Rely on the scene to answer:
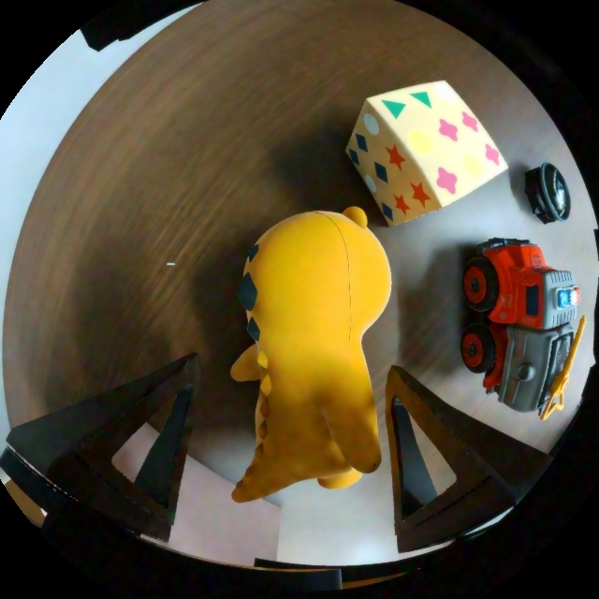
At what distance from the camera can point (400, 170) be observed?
8.8cm

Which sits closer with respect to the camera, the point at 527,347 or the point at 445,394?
the point at 527,347

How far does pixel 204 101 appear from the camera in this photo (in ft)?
0.412

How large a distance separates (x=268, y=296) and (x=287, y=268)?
12 millimetres

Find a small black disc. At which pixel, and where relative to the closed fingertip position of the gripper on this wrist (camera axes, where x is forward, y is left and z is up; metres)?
(547,187), offset (0.002, -0.197, 0.121)

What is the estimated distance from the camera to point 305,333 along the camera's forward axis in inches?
3.19

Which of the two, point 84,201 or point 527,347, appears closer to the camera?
point 527,347

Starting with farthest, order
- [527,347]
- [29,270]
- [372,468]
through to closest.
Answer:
1. [29,270]
2. [527,347]
3. [372,468]

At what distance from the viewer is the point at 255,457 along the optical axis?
0.101 meters

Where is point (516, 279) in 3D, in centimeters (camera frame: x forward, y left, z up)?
(9.1, -11.5, 1.1)

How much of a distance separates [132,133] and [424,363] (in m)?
0.282

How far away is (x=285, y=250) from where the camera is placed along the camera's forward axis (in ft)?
0.265

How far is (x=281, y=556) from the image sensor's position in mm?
176

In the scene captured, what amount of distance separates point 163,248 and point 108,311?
0.235ft

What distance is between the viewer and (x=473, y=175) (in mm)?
75

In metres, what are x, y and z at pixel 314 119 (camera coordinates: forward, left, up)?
(0.127, -0.010, 0.118)

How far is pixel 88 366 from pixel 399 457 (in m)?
0.239

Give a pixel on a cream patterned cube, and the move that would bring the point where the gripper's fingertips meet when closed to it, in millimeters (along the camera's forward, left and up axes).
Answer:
[423, 155], offset (-23, -52, 90)

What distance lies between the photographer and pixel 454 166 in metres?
0.075
